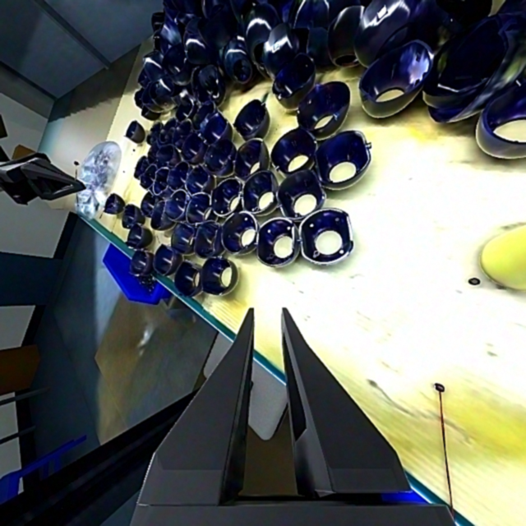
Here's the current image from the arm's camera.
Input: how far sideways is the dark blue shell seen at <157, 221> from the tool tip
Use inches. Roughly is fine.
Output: Approximately 10 inches to the left.
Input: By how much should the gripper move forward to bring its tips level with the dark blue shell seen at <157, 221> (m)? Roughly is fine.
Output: Approx. 0.30 meters.
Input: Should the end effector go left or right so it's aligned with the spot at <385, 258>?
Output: Right for the spot at <385, 258>.
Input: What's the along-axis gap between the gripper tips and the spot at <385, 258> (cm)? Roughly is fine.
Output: Approx. 8 centimeters.
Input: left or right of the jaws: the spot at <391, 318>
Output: Confirmed: right.
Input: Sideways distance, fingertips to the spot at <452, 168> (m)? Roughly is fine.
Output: It's 0.19 meters to the right.
